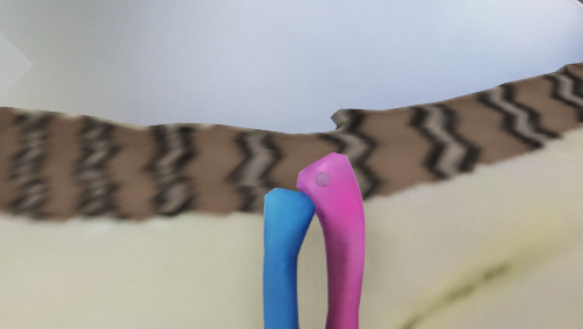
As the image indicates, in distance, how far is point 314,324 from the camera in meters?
0.113

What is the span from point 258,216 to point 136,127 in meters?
0.050

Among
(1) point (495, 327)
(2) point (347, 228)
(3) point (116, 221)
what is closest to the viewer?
(2) point (347, 228)

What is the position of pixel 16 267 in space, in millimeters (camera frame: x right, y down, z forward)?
(-73, 28, 129)

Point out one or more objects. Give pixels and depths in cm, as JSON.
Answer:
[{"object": "pink blue thread snips", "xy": [342, 226], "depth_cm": 8.3}]

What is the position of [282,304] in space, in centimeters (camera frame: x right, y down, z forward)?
(-0.1, 2.4, 8.1)

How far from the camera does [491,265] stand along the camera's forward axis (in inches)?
4.45

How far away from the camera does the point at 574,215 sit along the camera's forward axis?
0.114 m

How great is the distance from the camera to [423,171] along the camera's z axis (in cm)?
12.4

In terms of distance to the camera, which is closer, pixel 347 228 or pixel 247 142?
pixel 347 228

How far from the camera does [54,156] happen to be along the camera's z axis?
0.464 ft

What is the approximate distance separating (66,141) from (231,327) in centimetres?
7.5

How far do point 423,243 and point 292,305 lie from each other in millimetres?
46

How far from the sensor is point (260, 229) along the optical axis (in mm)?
121

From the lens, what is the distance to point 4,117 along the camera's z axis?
0.474 feet

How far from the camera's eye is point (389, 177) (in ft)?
0.408

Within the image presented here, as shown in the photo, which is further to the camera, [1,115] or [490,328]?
[1,115]

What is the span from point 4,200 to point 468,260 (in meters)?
0.127
